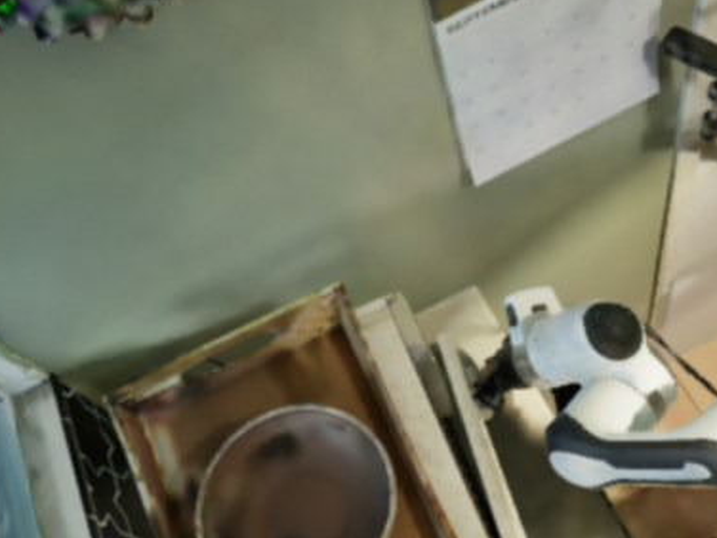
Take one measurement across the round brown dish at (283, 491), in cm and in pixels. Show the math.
Real size ≈ 25.3 cm
Edges: (196, 507), (396, 507)
Size in the image = 396 - 196 = 200 px
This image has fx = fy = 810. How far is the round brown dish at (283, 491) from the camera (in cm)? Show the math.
Depth = focal length · real size / size in the image = 810 · 25.3 / 200 = 102.5 cm
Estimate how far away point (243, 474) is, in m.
1.034
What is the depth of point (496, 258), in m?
1.430
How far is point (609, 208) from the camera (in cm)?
145.0
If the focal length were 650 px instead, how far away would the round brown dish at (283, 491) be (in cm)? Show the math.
Depth = focal length · real size / size in the image = 650 · 25.3 / 200 = 82.2 cm
